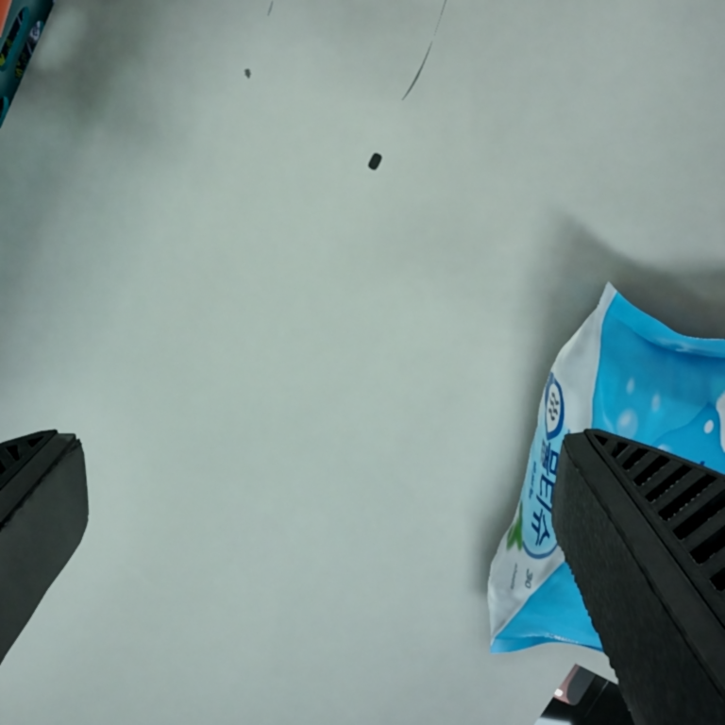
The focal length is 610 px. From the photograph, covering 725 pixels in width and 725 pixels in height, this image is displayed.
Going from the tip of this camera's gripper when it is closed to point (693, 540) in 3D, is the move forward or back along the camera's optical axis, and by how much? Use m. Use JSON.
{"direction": "back", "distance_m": 0.039}

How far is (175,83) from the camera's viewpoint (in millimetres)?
226

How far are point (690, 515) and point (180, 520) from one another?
0.21 meters

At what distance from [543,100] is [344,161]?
0.08m

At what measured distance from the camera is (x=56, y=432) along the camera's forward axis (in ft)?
0.40

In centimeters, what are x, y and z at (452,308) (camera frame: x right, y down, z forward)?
(3.7, -2.2, 24.7)

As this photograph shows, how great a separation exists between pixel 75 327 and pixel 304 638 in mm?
164

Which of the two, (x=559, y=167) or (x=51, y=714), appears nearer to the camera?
(x=559, y=167)

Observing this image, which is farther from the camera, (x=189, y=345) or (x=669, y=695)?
(x=189, y=345)

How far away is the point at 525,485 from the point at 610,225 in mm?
112

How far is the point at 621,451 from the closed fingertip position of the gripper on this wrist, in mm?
60

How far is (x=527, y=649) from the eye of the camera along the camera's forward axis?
27.6 centimetres

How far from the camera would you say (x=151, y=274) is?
0.24 meters

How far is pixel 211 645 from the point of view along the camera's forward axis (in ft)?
0.87

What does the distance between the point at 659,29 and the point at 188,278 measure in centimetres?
20.6

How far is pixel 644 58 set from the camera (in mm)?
235

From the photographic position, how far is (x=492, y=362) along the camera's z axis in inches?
9.93

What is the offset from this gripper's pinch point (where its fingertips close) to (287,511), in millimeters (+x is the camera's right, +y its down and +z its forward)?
(-24, 39, 129)

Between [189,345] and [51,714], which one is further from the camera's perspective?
[51,714]

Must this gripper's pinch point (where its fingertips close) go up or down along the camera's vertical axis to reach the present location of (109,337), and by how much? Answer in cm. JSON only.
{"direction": "up", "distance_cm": 3.4}

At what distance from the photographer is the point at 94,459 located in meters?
0.25

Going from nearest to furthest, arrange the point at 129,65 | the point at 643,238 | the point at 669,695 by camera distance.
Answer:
the point at 669,695 < the point at 129,65 < the point at 643,238

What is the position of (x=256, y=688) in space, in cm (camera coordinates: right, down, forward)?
(-4.7, 14.5, 27.1)

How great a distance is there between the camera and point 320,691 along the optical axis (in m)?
0.27

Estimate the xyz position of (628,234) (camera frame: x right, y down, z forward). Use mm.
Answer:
(108, -52, 247)

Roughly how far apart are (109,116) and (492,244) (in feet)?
0.51

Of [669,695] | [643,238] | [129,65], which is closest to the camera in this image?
[669,695]
